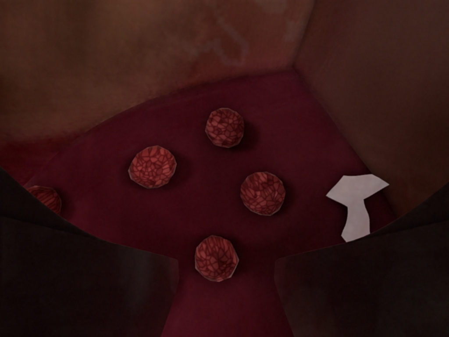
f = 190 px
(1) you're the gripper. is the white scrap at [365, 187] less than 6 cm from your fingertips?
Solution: no
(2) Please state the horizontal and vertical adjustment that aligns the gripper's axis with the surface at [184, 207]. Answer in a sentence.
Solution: The alignment correction needed for the surface at [184, 207] in the gripper's own frame is 2.9 cm to the left and 1.2 cm up.
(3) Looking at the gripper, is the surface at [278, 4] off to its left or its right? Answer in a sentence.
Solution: Horizontally, the surface at [278, 4] is offset from the gripper to the right.
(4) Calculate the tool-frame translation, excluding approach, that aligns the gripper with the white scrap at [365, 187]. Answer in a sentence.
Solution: The in-plane displacement from the gripper axis to the white scrap at [365, 187] amounts to 8.9 cm to the right and 3.0 cm up.
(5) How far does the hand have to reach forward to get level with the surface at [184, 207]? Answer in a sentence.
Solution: Along the tool axis, the surface at [184, 207] sits beyond the tool tip by 4.4 cm.
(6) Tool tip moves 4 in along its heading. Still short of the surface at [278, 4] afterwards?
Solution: no
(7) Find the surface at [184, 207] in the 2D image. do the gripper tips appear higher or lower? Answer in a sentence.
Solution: In the 2D image, the gripper tips appear lower than the surface at [184, 207].
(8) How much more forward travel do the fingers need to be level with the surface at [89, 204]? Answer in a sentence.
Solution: The surface at [89, 204] lies ahead of the gripper tips, along the gripper axis, by 4.4 cm.
